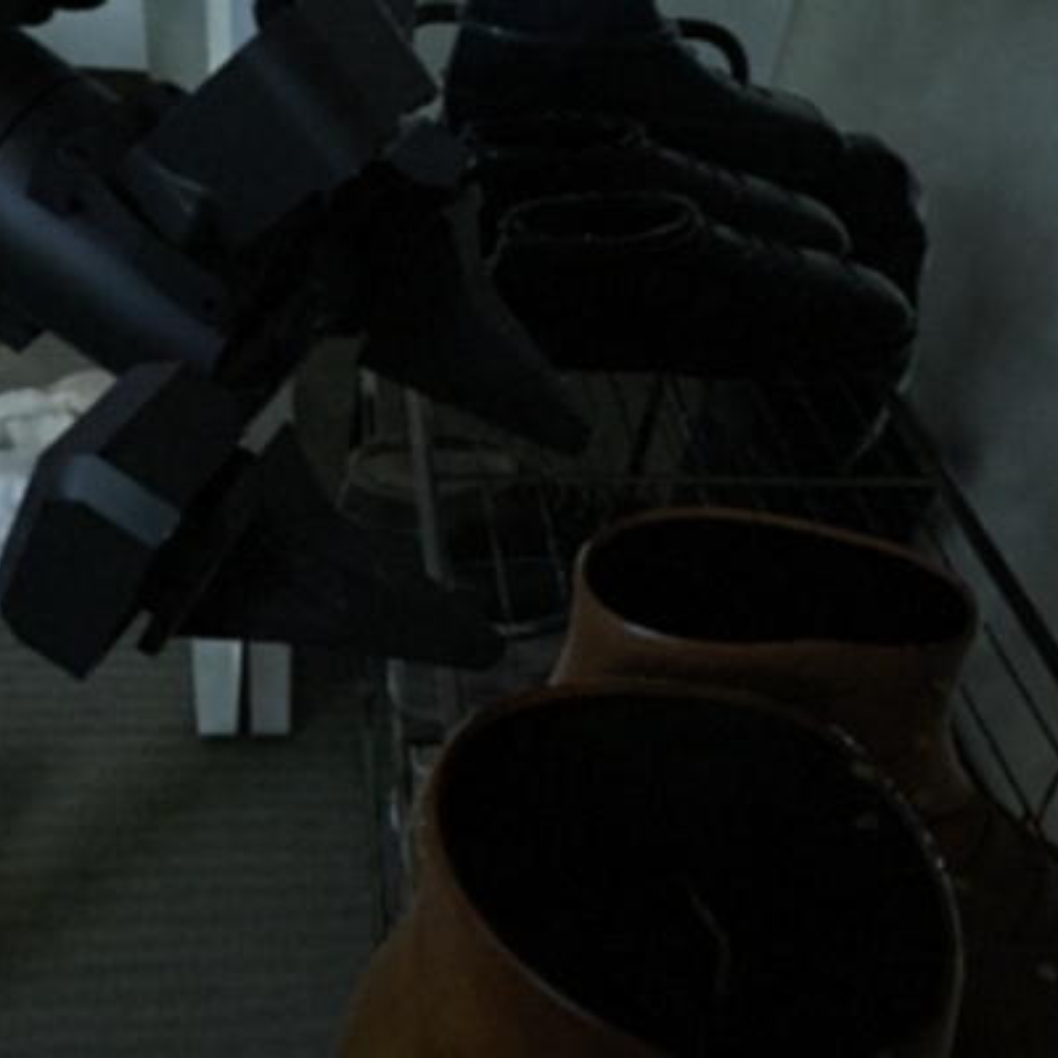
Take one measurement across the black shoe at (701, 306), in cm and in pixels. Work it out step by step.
Physical span ≈ 8.8 cm
Endpoints: (697, 378), (707, 217)
Apparent span = sqrt((707 - 697)^2 + (378 - 217)^2) = 161 px
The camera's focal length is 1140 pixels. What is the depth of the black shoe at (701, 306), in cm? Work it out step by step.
Distance from the camera = focal length * physical span / apparent span = 1140 * 8.8 / 161 = 62.3 cm
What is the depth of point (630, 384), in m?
1.60
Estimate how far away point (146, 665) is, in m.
1.14
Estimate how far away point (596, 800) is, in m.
0.26
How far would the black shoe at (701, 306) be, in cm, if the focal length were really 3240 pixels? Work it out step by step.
Distance from the camera = focal length * physical span / apparent span = 3240 * 8.8 / 161 = 177.1 cm
